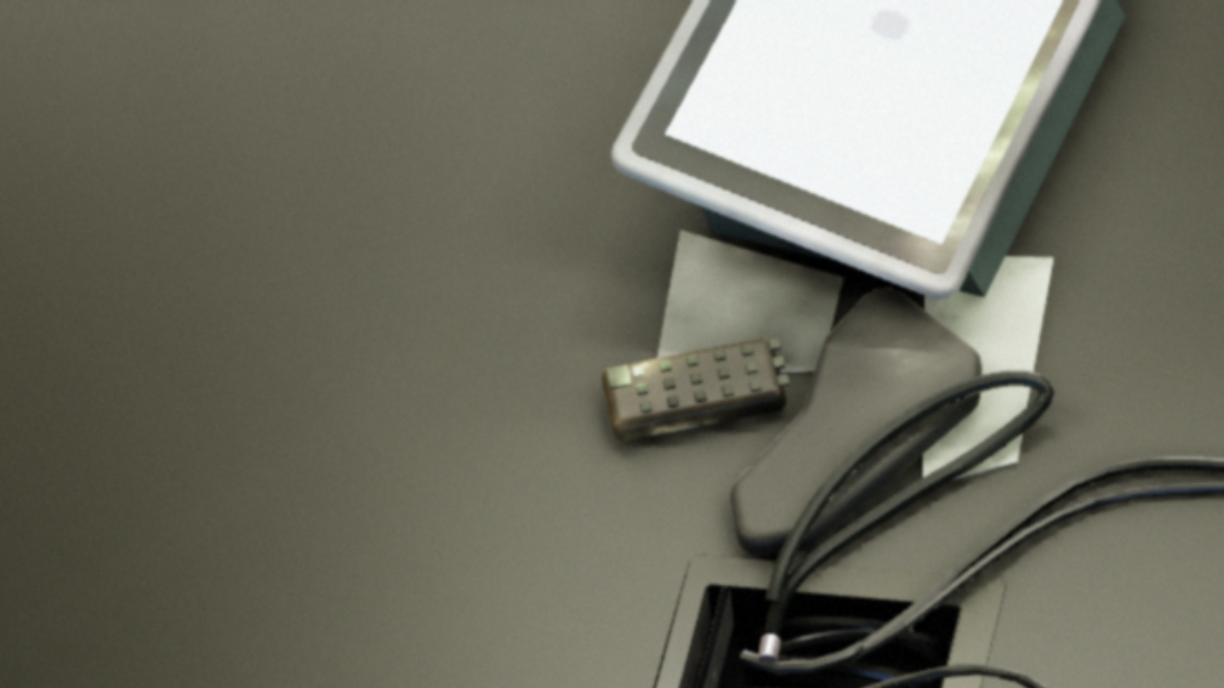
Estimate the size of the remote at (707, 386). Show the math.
Actual span ≈ 8.8 cm
Opposite edges: (607, 406), (779, 372)
Span in pixels = √((779 - 607)² + (406 - 372)²) = 175 px
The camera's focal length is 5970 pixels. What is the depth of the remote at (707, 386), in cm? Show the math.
Distance = focal length · actual span / span in pixels = 5970 · 8.8 / 175 = 300.2 cm
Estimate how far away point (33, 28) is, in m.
3.234
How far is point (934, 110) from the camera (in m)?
3.032
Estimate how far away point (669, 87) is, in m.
3.026
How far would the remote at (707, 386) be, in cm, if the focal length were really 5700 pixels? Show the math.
Distance = focal length · actual span / span in pixels = 5700 · 8.8 / 175 = 286.6 cm
